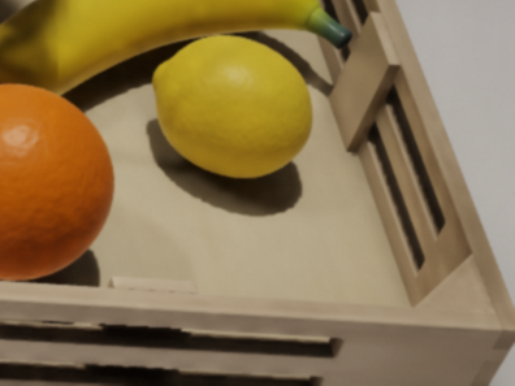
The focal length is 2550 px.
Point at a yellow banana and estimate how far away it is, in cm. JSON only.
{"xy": [107, 13], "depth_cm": 98.7}
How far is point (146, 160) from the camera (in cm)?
98.5
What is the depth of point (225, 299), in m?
0.871
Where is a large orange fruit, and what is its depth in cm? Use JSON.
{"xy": [11, 212], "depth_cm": 87.1}
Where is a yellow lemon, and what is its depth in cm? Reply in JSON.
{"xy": [258, 115], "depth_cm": 95.5}
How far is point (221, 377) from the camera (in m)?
0.900
